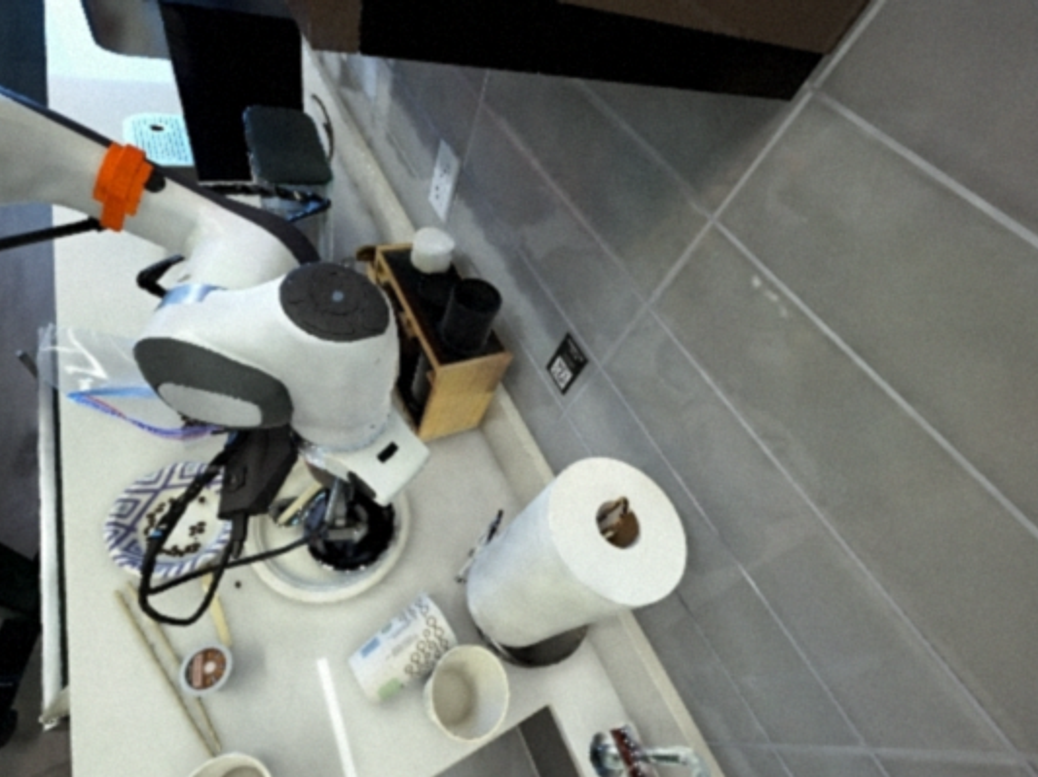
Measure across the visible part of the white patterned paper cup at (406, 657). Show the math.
Physical span ≈ 7.0 cm
Opposite edges: (382, 629), (422, 675)
Span in the image = sqrt((422 - 382)^2 + (675 - 629)^2) = 61 px
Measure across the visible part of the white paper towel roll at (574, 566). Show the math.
Physical span ≈ 12.9 cm
Opposite edges: (547, 486), (593, 620)
Span in the image = sqrt((593 - 547)^2 + (620 - 486)^2) = 142 px
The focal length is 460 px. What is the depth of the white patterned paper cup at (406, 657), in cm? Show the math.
Depth = focal length * physical span / span in the image = 460 * 7.0 / 61 = 52.8 cm
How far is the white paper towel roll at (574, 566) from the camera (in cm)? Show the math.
Depth = focal length * physical span / span in the image = 460 * 12.9 / 142 = 41.8 cm
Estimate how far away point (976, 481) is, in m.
0.285
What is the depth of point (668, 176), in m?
0.422
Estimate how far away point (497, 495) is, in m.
0.765
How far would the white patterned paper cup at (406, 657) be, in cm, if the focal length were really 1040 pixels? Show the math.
Depth = focal length * physical span / span in the image = 1040 * 7.0 / 61 = 119.3 cm
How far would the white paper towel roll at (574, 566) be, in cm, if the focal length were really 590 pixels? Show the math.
Depth = focal length * physical span / span in the image = 590 * 12.9 / 142 = 53.6 cm
